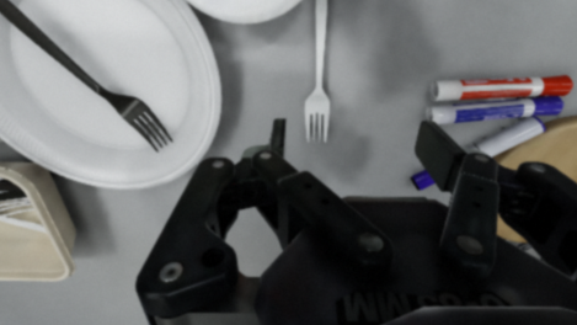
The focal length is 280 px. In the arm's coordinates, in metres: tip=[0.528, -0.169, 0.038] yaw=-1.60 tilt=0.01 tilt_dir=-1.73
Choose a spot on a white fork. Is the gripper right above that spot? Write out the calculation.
White fork: pixel (319, 95)
Where the gripper would land: (330, 77)
Gap right in the picture: about -0.011 m
Gap up in the picture: about -0.013 m
Picture right, in the arm's axes = (cos(yaw), sin(yaw)) = (cos(-1.60), sin(-1.60)) = (-0.029, -1.000)
Picture up, in the arm's axes = (-sin(yaw), cos(yaw)) = (1.000, -0.029)
Move = gap right * picture right + gap up * picture up = -0.011 * (-0.029, -1.000) + (-0.013) * (1.000, -0.029) = (-0.013, 0.011) m
New position = tip + move = (0.528, -0.169) + (-0.013, 0.011) = (0.515, -0.158) m
Length of the move = sqrt((-0.013)^2 + 0.011^2) = 0.017 m
Lined up (within 0.02 m)? 0.017 < 0.02, so yes
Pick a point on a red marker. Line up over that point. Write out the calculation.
Red marker: pixel (439, 94)
Where the gripper would land: (330, 77)
Gap right in the picture: about 0.094 m
Gap up in the picture: about -0.009 m
Picture right, in the arm's axes = (cos(yaw), sin(yaw)) = (cos(-1.60), sin(-1.60)) = (-0.029, -1.000)
Picture up, in the arm's axes = (-sin(yaw), cos(yaw)) = (1.000, -0.029)
Move = gap right * picture right + gap up * picture up = 0.094 * (-0.029, -1.000) + (-0.009) * (1.000, -0.029) = (-0.012, -0.094) m
New position = tip + move = (0.528, -0.169) + (-0.012, -0.094) = (0.516, -0.263) m
Length of the move = sqrt((-0.012)^2 + (-0.094)^2) = 0.095 m
Already lined up (within 0.02 m)? 0.095 >= 0.02, so no
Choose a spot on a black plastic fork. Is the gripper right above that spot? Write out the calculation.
Black plastic fork: pixel (135, 106)
Where the gripper would land: (330, 77)
Gap right in the picture: about -0.183 m
Gap up in the picture: about -0.027 m
Picture right, in the arm's axes = (cos(yaw), sin(yaw)) = (cos(-1.60), sin(-1.60)) = (-0.029, -1.000)
Picture up, in the arm's axes = (-sin(yaw), cos(yaw)) = (1.000, -0.029)
Move = gap right * picture right + gap up * picture up = -0.183 * (-0.029, -1.000) + (-0.027) * (1.000, -0.029) = (-0.022, 0.184) m
New position = tip + move = (0.528, -0.169) + (-0.022, 0.184) = (0.506, 0.015) m
Length of the move = sqrt((-0.022)^2 + 0.184^2) = 0.185 m
Lined up (within 0.02 m)? 0.185 >= 0.02, so no
